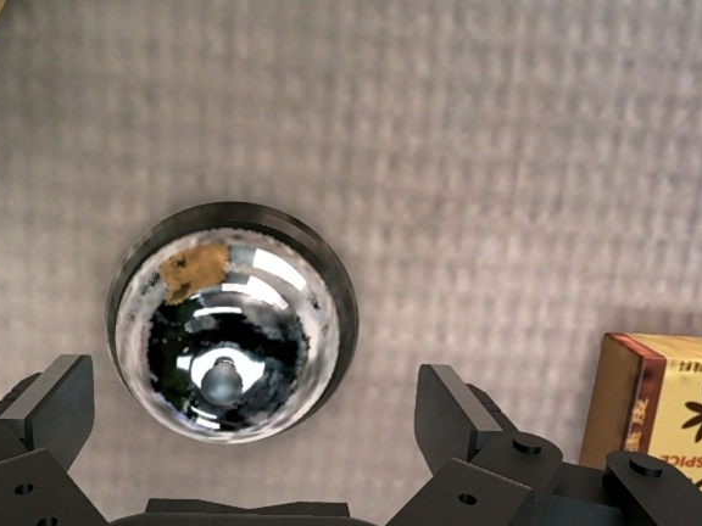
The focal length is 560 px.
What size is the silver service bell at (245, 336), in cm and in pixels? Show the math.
Actual size ≈ 8.0 cm
Endpoints: (143, 234), (319, 410)
Size in pixels = √((319 − 143)² + (410 − 234)²) = 249 px
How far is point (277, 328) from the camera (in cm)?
14.8
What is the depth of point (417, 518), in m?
0.073
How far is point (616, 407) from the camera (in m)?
0.183
